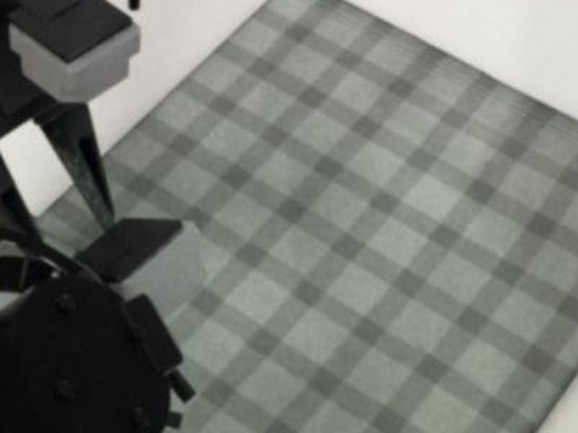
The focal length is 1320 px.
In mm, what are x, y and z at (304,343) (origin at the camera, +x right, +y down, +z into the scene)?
(8, 68, 709)

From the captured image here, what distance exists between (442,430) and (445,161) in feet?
0.59

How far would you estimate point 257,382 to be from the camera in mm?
693

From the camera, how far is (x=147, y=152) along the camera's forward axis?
0.78m

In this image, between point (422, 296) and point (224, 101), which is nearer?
point (422, 296)

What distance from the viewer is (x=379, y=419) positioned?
68.3cm

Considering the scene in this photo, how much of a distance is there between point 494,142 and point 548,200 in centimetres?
5.1

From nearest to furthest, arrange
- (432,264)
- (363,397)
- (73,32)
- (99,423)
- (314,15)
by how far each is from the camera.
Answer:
(99,423) → (73,32) → (363,397) → (432,264) → (314,15)

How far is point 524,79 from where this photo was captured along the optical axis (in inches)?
32.92

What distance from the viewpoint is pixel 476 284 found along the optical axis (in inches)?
28.94

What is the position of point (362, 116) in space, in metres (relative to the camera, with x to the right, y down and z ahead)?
(0.045, -0.061, 0.806)

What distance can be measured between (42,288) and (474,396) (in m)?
0.36

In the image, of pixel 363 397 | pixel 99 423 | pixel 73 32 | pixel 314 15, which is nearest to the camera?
pixel 99 423

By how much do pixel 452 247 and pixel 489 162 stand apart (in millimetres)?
68

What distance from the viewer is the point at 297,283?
0.73m

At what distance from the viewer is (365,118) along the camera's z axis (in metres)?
0.81

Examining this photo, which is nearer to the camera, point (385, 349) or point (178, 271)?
point (178, 271)

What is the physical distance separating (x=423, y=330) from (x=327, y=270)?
0.209 ft

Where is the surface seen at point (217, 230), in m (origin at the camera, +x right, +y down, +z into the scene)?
(-0.041, 0.008, 0.751)

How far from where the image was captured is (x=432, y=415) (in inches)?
26.99

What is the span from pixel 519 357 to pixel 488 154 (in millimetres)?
140

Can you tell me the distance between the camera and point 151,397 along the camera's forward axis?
1.305ft

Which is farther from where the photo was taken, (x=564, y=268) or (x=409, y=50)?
(x=409, y=50)
